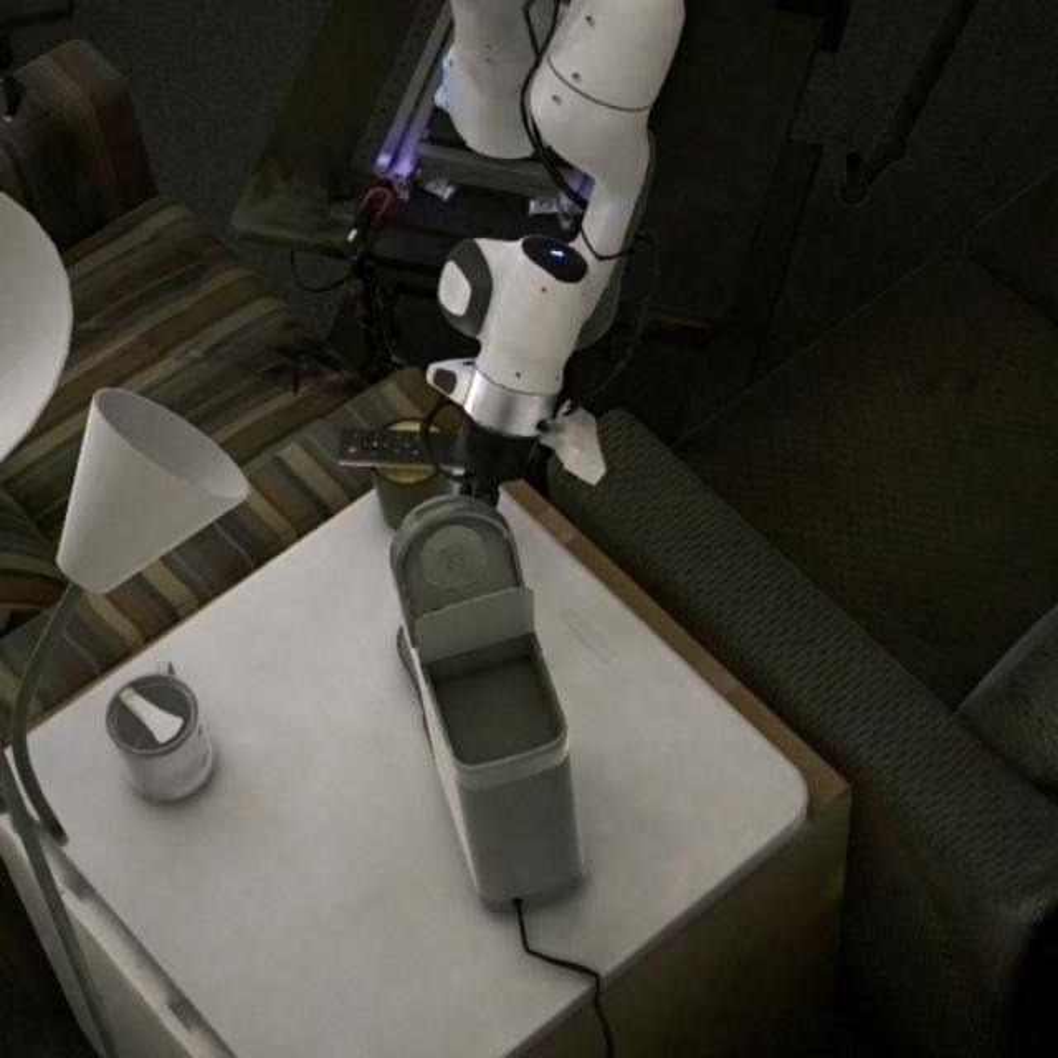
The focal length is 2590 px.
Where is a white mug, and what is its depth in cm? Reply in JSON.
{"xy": [159, 774], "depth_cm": 256.3}
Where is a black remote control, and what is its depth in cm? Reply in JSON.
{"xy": [354, 445], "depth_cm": 270.2}
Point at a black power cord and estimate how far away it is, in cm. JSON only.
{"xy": [597, 977], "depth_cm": 246.3}
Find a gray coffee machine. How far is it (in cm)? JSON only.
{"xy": [476, 587], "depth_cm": 234.0}
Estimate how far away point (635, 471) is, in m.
2.873
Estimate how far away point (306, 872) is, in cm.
255.8
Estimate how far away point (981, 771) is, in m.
2.628
